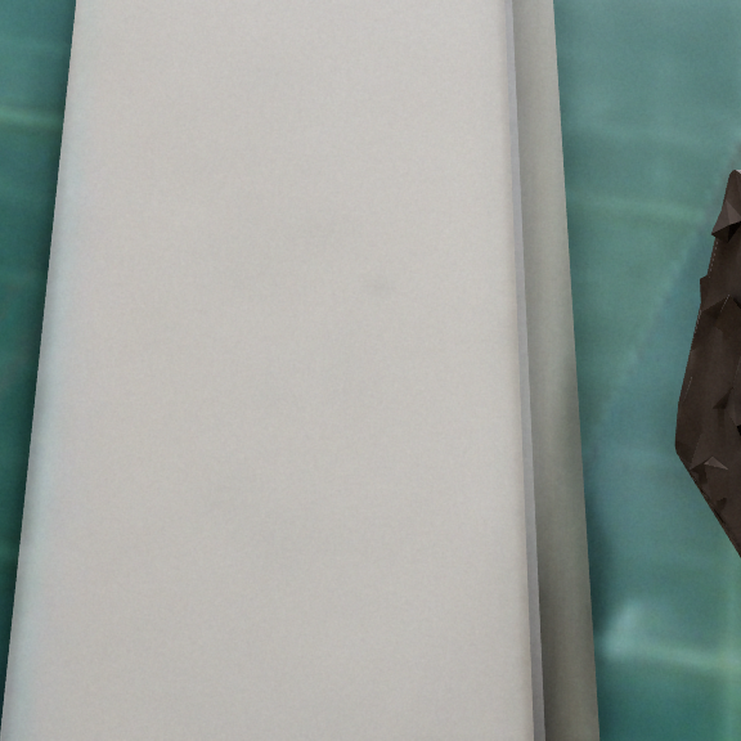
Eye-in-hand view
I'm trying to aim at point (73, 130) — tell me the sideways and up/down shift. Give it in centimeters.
Left: 2.1cm; up: 1.0cm
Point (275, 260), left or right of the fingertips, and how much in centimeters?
Left: 0.2cm
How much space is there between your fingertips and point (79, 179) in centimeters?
2.6cm
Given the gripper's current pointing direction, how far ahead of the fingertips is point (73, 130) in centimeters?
2.0cm
